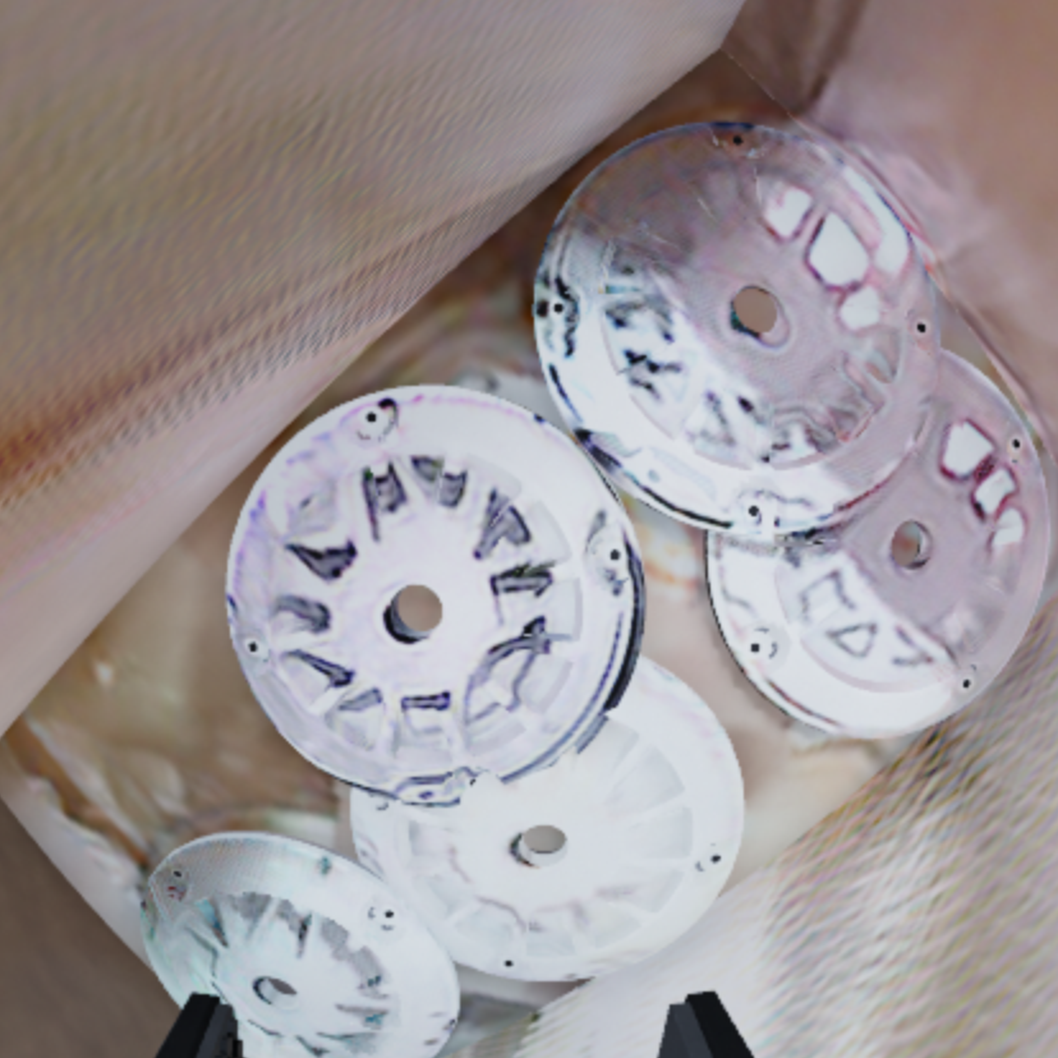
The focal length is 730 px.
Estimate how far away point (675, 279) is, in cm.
20.8
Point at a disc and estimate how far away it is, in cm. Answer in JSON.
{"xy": [934, 612], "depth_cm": 20.6}
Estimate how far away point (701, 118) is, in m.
0.22
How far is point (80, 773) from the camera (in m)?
0.27
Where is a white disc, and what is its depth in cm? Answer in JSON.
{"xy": [578, 601], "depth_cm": 21.8}
